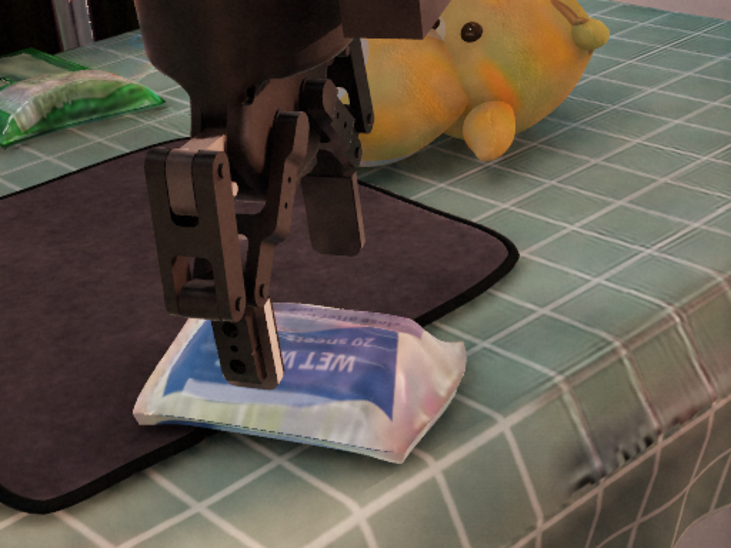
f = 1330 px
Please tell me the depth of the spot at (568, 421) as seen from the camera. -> 553 mm
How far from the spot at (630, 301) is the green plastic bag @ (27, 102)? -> 458 mm
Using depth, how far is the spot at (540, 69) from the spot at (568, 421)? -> 272 mm
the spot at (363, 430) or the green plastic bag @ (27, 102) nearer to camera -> The spot at (363, 430)
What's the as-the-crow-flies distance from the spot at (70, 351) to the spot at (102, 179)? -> 215 mm
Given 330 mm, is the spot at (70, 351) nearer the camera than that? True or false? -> False
